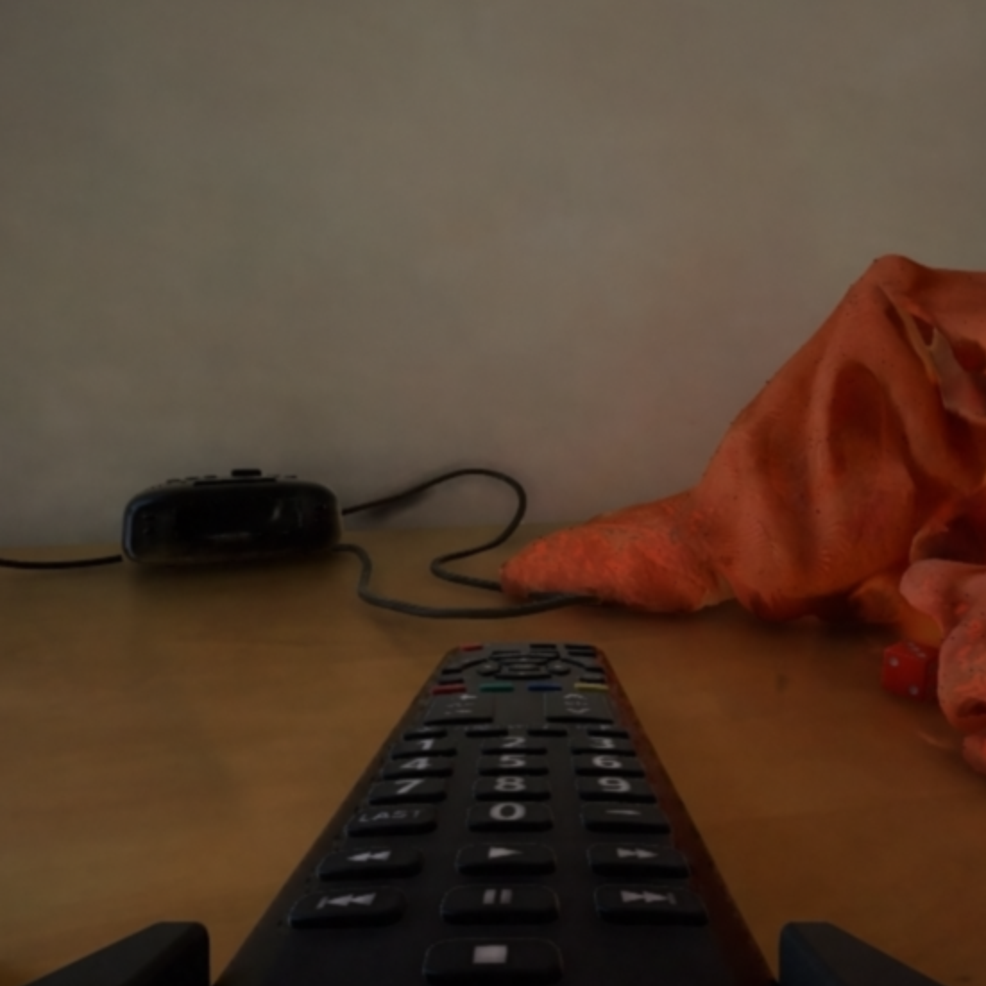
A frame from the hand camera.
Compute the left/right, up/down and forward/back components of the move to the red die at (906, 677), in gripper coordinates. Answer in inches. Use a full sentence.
In the gripper's own frame, the offset from the fingertips to the red die at (906, 677) is 4.9 in to the right, 0.7 in down and 7.2 in forward.
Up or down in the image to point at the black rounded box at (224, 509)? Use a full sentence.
The gripper, to aim squarely at the black rounded box at (224, 509), must move in the image up.
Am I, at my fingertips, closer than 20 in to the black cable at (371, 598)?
yes
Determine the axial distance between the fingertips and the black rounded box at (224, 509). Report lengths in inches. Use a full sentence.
Projected onto the approach axis, the distance from the fingertips to the black rounded box at (224, 509) comes to 13.2 in.
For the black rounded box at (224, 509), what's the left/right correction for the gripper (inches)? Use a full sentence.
To be in line with the black rounded box at (224, 509), the fingertips should slide 6.1 in to the left.
